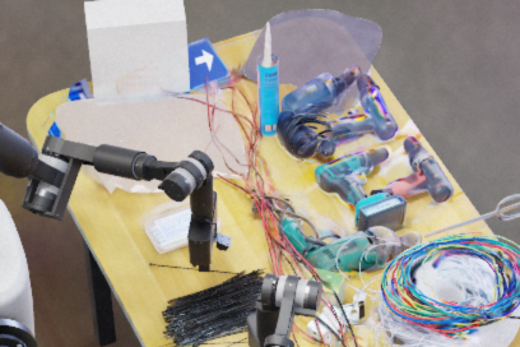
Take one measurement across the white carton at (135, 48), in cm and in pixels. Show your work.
Actual size ≈ 21.7 cm
Opposite edges: (89, 52), (187, 44)
Size in pixels = √((187 - 89)² + (52 - 44)²) = 98 px
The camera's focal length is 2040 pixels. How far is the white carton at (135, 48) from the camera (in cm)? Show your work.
Depth = focal length · actual size / size in pixels = 2040 · 21.7 / 98 = 451.7 cm
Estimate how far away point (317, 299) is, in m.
3.602
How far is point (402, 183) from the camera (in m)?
4.426
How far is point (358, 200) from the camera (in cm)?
439.7
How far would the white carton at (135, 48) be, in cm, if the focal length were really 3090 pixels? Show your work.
Depth = focal length · actual size / size in pixels = 3090 · 21.7 / 98 = 684.2 cm
